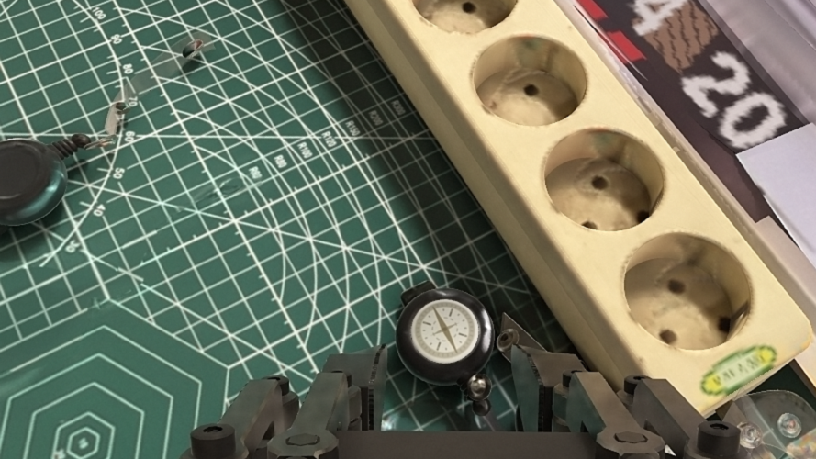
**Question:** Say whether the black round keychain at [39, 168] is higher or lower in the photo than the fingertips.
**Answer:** The black round keychain at [39, 168] is higher in the photo.

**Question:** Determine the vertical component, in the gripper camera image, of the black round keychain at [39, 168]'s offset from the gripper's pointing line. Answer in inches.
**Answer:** In the gripper frame, the vertical correction needed to align with the black round keychain at [39, 168] is 2.1 inches up.

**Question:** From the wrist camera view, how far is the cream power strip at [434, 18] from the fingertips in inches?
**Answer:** The cream power strip at [434, 18] is located 5.4 inches from the end effector's fingertips.

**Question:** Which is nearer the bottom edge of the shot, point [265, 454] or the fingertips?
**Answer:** Point [265, 454] is nearer the bottom of the shot than the fingertips.

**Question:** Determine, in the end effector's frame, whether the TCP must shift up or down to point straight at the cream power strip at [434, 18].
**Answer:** In the gripper's own frame, pointing straight at the cream power strip at [434, 18] requires the gripper to move up.

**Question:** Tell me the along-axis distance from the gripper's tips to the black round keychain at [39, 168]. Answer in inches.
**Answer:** Ignoring sideways offset, the black round keychain at [39, 168] is ahead of the fingertips along the gripper's axis by 2.2 inches.

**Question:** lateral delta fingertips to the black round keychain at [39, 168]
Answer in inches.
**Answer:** The left-right offset of the black round keychain at [39, 168] with respect to the end effector is 5.5 inches to the left.

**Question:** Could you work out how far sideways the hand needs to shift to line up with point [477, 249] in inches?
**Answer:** The left-right offset of point [477, 249] with respect to the end effector is 0.5 inches to the right.

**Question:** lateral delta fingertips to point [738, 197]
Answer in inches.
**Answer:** To be in line with point [738, 197], the fingertips should slide 3.9 inches to the right.

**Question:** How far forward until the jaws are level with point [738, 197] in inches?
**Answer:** In the gripper's forward direction, the gap from the tips to point [738, 197] measures 1.3 inches.

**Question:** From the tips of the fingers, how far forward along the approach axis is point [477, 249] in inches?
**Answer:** Moving straight along its axis, the tool tip reaches the level of point [477, 249] after 2.1 inches.

